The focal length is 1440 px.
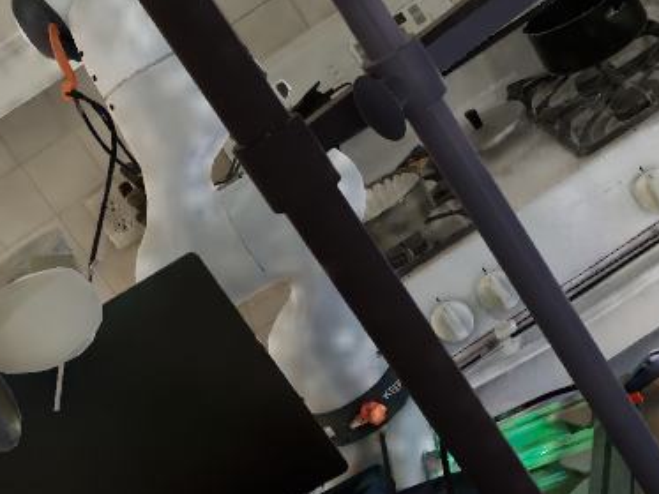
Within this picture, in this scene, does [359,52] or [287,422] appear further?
[359,52]

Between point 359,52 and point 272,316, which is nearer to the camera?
point 272,316

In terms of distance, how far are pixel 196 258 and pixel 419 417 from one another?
447 millimetres

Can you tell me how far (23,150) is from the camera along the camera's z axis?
2528mm

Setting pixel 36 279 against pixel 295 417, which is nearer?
pixel 36 279

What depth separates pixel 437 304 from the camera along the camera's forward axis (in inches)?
78.42

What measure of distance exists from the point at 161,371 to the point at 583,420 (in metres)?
0.531

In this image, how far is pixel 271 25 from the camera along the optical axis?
2.525m

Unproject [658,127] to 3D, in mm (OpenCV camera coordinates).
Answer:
(447, -162, 1968)

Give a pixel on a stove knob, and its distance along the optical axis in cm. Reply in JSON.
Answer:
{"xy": [449, 327], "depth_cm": 198.2}

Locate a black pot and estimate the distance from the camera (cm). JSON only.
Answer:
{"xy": [589, 39], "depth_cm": 221.5}

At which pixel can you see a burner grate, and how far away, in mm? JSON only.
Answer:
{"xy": [652, 55], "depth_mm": 2217}

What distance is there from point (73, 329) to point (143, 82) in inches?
18.31

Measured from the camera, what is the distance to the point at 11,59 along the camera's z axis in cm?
218.0

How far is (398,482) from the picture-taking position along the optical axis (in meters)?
1.453

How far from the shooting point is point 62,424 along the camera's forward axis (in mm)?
1198

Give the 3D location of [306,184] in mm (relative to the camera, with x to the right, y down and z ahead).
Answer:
(-16, -45, 1029)

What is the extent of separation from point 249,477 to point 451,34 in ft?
1.351

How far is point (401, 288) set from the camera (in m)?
1.068

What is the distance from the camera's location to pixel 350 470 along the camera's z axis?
1483 millimetres
